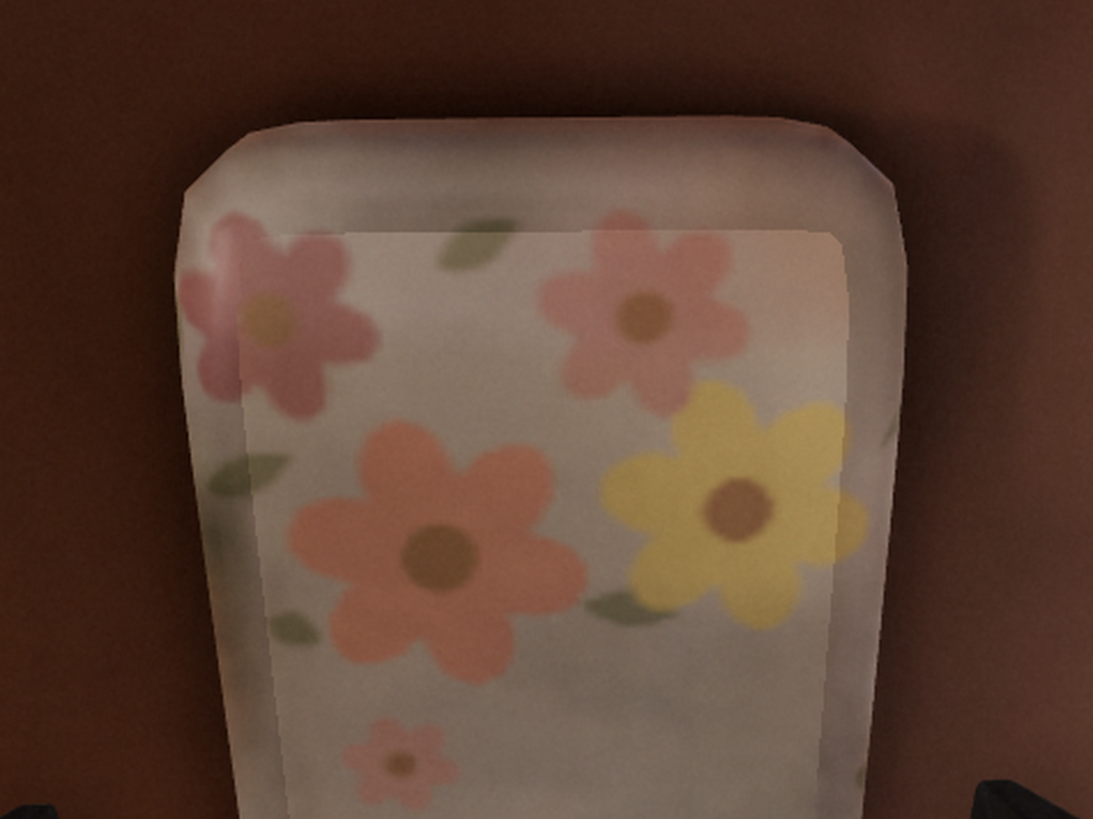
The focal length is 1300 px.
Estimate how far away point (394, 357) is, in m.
0.098
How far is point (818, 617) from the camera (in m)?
0.108
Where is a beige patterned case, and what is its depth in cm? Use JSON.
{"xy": [436, 470], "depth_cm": 10.2}
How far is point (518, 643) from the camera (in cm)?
10.8
